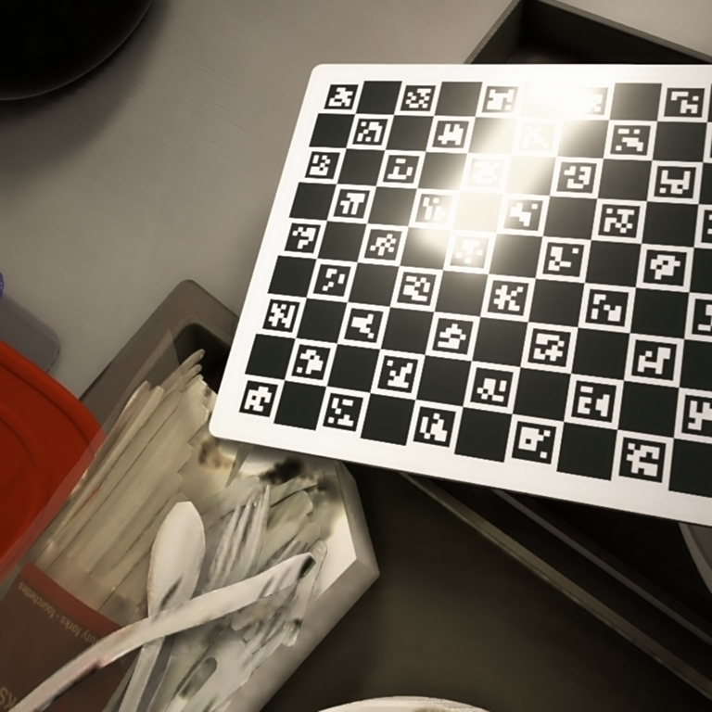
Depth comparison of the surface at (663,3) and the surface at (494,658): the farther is the surface at (663,3).
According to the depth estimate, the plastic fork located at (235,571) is 12.5 in from the camera.
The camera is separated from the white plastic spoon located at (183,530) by 12.7 in.
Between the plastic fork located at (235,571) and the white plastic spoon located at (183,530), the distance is 1.1 in.
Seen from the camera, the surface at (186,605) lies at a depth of 12.0 in.
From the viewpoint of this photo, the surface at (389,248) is 13.6 in away.
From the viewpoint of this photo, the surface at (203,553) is 12.5 in away.
